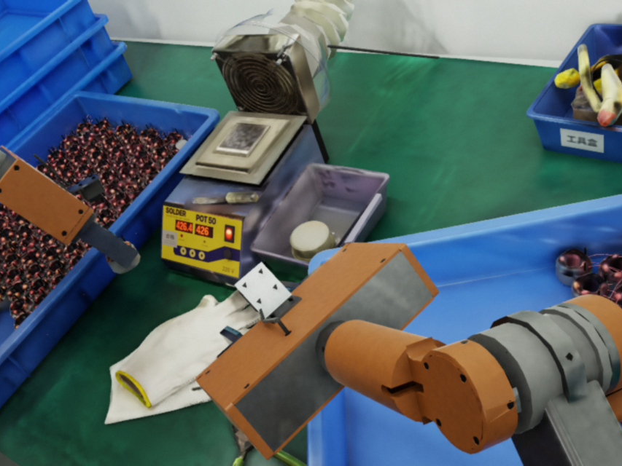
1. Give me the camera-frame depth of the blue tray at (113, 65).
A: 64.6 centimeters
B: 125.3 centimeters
B
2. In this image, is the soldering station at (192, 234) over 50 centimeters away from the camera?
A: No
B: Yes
B
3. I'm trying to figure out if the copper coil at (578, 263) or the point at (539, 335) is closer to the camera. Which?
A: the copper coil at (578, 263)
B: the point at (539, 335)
B
